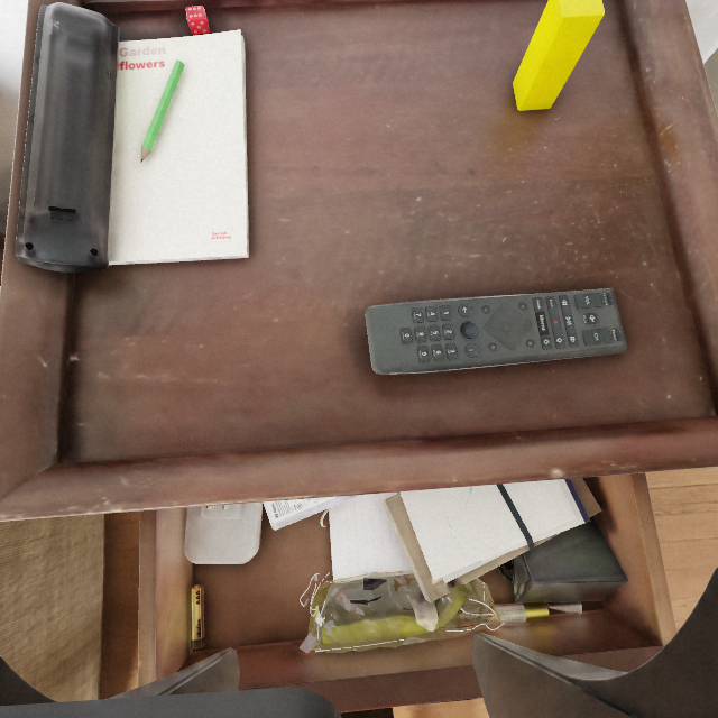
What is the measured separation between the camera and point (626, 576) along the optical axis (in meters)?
0.36

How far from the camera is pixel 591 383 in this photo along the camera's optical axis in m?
0.32

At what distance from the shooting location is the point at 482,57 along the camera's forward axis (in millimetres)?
380

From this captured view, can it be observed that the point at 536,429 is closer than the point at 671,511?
Yes

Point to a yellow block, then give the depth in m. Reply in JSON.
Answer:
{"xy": [534, 92], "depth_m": 0.350}

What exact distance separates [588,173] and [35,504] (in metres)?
0.44

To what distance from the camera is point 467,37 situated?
0.38m

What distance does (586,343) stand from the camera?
0.31 m

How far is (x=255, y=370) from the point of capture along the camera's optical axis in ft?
1.05

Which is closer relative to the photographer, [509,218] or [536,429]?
[536,429]

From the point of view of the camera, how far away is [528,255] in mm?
343

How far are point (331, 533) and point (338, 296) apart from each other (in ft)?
0.67

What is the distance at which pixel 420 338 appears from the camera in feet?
0.99

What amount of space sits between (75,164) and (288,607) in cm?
37.5

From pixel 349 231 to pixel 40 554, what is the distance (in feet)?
2.29

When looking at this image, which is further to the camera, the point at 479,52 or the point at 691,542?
the point at 691,542

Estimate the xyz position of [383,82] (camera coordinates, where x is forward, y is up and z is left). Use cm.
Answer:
(37.3, 22.2, -1.9)

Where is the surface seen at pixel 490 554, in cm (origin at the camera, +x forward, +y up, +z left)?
(35.7, -15.1, -10.1)

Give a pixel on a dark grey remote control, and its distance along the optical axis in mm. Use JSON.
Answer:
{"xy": [477, 322], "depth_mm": 307}
